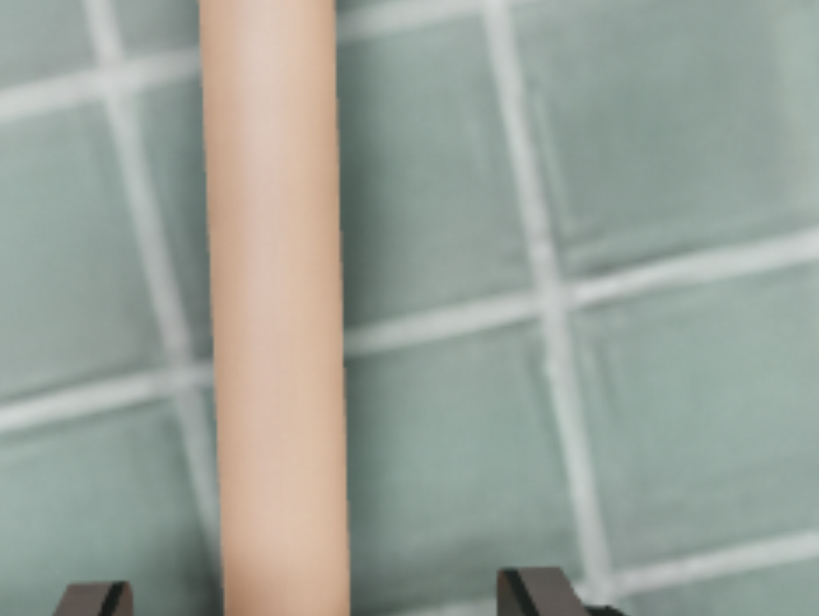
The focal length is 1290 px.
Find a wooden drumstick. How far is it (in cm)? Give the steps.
Location: (274, 372)
Edge pixels: (214, 310), (342, 305)
Span in the image = sqrt((342 - 214)^2 + (310 - 305)^2) = 128 px
Real span ≈ 1.5 cm
Depth = focal length * real span / span in the image = 1290 * 1.5 / 128 = 15.1 cm
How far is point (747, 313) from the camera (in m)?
0.164
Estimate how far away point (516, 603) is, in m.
0.139
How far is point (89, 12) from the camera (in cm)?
16.0
